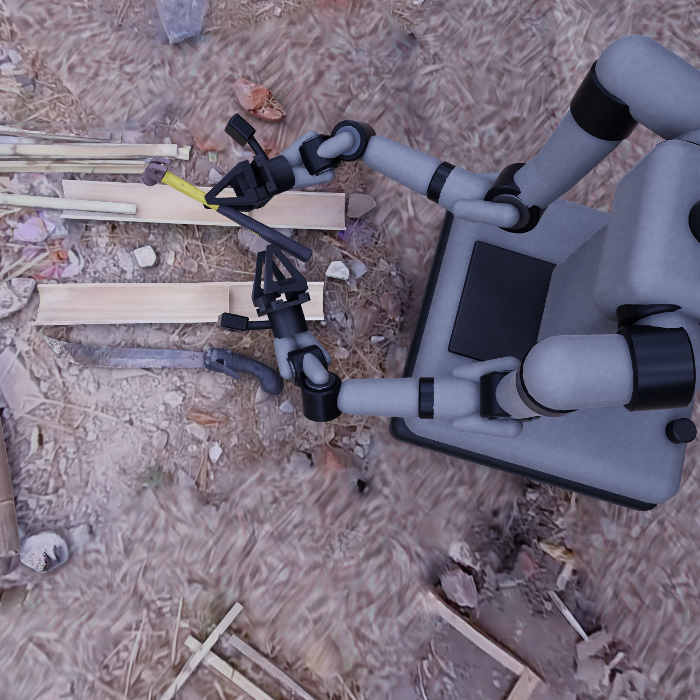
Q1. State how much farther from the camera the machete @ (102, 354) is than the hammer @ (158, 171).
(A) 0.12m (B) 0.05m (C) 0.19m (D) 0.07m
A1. C

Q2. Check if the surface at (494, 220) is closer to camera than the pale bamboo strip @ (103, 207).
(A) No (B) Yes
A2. B

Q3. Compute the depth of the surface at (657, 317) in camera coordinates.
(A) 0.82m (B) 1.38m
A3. A

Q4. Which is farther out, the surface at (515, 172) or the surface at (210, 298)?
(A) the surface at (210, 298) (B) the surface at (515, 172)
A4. A

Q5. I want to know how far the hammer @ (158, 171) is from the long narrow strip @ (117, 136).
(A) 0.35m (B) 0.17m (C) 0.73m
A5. A

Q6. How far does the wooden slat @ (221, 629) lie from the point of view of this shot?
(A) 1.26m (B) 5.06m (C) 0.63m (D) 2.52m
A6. A

